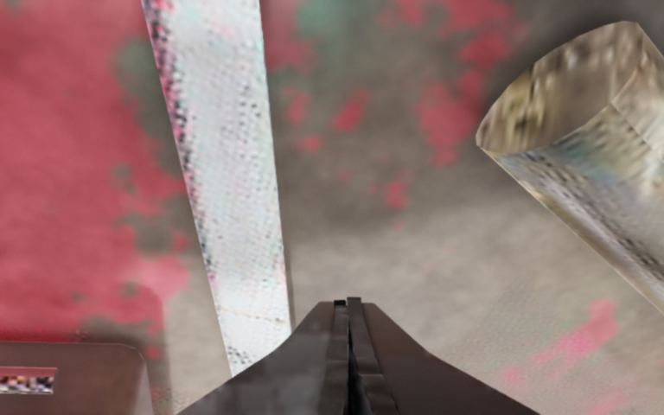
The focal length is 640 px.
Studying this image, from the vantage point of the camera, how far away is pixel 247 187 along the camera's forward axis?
0.17m

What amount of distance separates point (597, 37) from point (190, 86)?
91 millimetres

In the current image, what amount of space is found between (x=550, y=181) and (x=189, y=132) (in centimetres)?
8.5

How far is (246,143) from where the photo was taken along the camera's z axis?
0.519 feet

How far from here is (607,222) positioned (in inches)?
5.99

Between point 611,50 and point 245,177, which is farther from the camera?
point 245,177

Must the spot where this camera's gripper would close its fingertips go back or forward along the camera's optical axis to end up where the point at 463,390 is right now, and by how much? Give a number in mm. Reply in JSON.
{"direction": "back", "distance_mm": 52}

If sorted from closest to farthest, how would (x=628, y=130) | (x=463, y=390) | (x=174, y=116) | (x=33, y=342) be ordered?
1. (x=463, y=390)
2. (x=628, y=130)
3. (x=174, y=116)
4. (x=33, y=342)

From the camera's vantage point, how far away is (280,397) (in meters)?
0.07

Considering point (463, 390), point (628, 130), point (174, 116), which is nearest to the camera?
point (463, 390)

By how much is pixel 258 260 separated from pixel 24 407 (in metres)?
0.08

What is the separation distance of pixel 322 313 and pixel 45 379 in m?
0.10

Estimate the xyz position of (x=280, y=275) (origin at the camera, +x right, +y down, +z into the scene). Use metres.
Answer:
(-0.015, 0.020, 0.189)

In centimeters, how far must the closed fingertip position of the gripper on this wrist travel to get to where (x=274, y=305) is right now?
7.8

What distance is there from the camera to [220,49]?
0.14 meters

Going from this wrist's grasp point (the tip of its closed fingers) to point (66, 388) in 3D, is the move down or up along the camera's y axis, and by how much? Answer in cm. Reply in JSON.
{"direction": "down", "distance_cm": 3.3}

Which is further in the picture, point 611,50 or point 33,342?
point 33,342

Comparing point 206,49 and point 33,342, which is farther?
point 33,342

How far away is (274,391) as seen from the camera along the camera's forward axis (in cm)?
7.0

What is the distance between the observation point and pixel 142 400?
0.694ft

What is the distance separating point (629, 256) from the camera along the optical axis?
0.16 meters

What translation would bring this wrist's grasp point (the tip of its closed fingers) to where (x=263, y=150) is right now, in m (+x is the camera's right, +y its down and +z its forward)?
(-0.020, -0.037, 0.037)

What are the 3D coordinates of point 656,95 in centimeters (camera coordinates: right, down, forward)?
(6.6, -2.3, 13.1)

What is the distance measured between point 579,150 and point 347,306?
0.206 feet

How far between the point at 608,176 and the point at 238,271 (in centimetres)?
10.3

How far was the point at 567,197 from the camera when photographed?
149 mm

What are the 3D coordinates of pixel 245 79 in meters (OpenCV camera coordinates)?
(-0.020, -0.029, 0.147)
